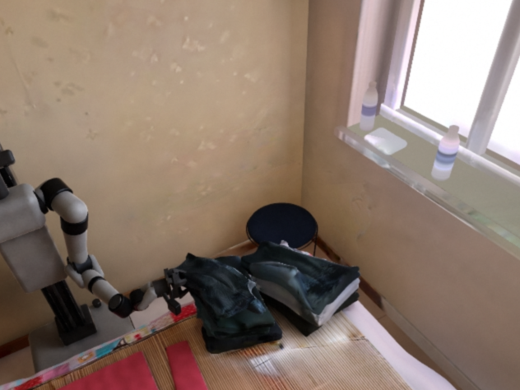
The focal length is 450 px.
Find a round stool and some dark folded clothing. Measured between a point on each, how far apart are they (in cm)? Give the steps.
Round stool: at (270, 219), depth ≈ 221.0 cm
Dark folded clothing: at (328, 280), depth ≈ 150.8 cm
Gap in the image plane ≈ 23.3 cm
Depth gap = 221.0 - 150.8 = 70.2 cm
Straight-line distance = sqrt(gap in the image plane^2 + depth gap^2) = sqrt(23.3^2 + 70.2^2) = 74.0 cm
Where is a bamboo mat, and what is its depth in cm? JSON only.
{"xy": [279, 380], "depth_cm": 145.9}
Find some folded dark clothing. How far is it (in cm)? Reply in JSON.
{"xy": [240, 335], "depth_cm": 150.9}
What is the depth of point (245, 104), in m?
2.035
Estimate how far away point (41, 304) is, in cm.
221.0
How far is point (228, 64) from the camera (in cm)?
187.8
